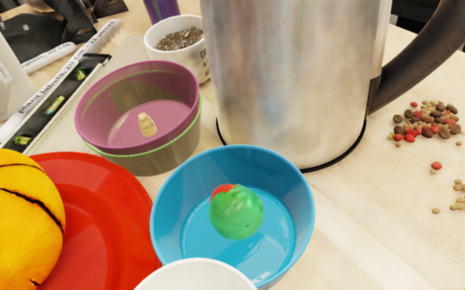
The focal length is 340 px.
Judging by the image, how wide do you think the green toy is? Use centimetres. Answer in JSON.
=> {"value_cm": 4.3}
